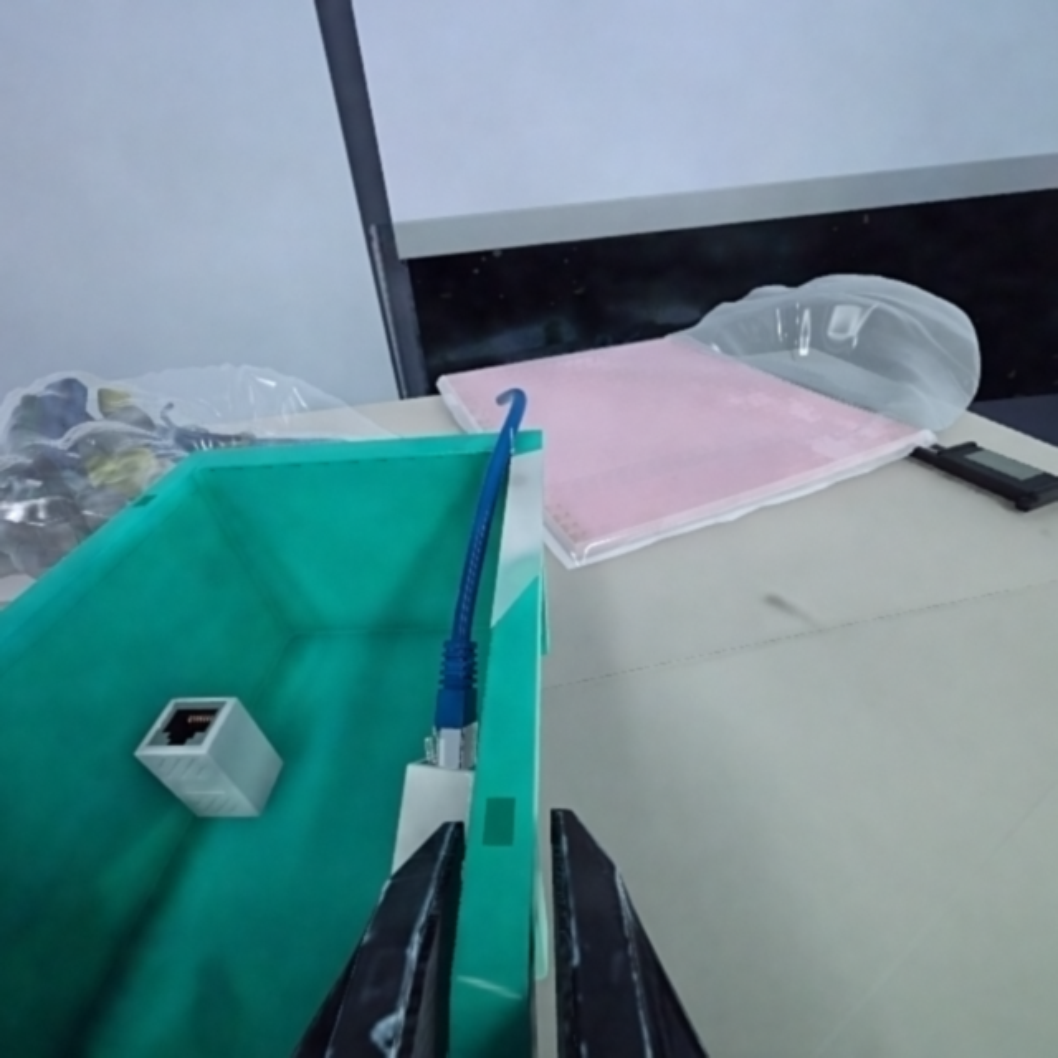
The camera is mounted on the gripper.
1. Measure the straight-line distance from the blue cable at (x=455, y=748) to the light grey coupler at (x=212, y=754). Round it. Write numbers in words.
six centimetres
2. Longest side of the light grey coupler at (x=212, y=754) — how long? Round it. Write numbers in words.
four centimetres
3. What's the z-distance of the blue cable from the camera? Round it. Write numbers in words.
twelve centimetres
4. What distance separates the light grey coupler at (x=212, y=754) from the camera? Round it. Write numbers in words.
thirteen centimetres
